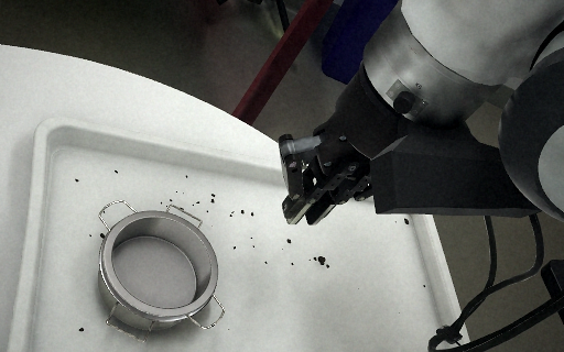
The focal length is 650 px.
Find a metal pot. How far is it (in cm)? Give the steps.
Position in the image: (141, 256)
Edges: (103, 247), (217, 280)
Apparent size = √((217 − 103)² + (280 − 247)²) = 119 px
Physical size ≈ 9.8 cm
Depth = focal length × physical size / apparent size = 650 × 9.8 / 119 = 53.5 cm
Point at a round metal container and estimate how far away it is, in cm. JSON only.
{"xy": [136, 316], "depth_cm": 51.7}
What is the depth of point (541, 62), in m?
0.325
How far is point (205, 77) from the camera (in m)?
1.846
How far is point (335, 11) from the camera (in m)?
2.244
